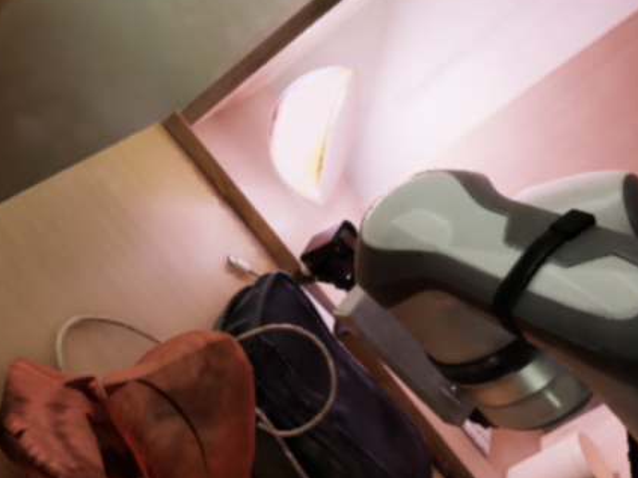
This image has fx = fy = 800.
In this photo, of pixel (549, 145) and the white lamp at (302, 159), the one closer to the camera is the white lamp at (302, 159).
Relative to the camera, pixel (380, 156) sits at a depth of 102.5 centimeters.
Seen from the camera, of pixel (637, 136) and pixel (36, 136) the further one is pixel (36, 136).
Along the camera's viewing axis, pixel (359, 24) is 97.4 centimeters out.
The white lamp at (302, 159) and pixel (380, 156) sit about 25.6 centimeters from each other.
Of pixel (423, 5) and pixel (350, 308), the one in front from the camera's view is pixel (350, 308).
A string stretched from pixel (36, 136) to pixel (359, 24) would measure 49.1 centimeters.
